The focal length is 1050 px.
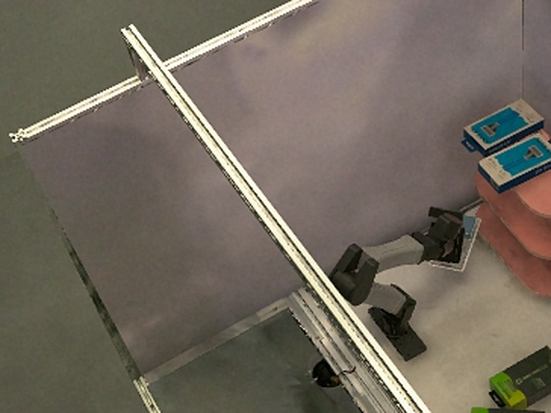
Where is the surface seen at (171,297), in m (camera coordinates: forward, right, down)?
(2.773, -0.274, 0.240)

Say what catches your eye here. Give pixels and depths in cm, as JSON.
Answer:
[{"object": "pink shelf", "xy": [548, 245], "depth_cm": 274.9}]

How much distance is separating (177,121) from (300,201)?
20.71 inches

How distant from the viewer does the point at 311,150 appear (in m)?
2.68

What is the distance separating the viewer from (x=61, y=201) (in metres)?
2.37

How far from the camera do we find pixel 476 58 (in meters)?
2.77

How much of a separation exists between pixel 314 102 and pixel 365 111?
7.08 inches

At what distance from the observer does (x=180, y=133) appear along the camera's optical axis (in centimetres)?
241.5

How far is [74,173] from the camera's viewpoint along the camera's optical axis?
233.2 centimetres

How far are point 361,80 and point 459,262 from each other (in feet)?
1.96

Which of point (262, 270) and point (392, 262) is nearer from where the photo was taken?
point (392, 262)

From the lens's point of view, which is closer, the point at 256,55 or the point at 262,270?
the point at 256,55

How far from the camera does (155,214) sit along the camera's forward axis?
2.54 m

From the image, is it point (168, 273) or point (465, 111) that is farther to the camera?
point (465, 111)

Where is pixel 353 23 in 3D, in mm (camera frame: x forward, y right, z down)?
(2466, 184, -432)

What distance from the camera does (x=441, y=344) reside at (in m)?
2.83

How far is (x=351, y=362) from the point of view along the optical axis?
9.324 ft

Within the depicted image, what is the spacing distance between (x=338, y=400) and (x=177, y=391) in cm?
44.5
